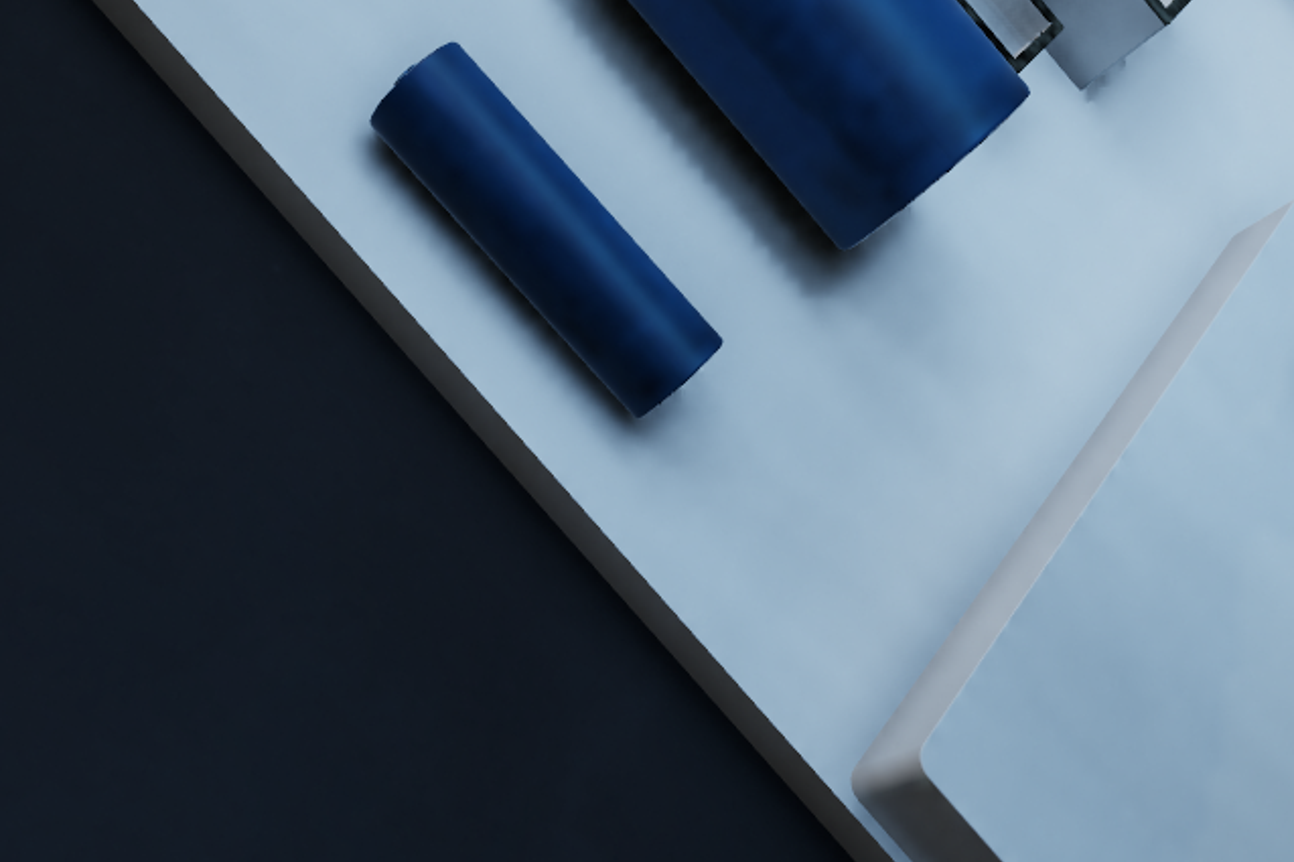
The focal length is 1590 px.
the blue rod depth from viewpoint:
192 mm.
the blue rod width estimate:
15 mm.
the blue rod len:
50 mm.
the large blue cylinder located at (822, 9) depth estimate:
206 mm.
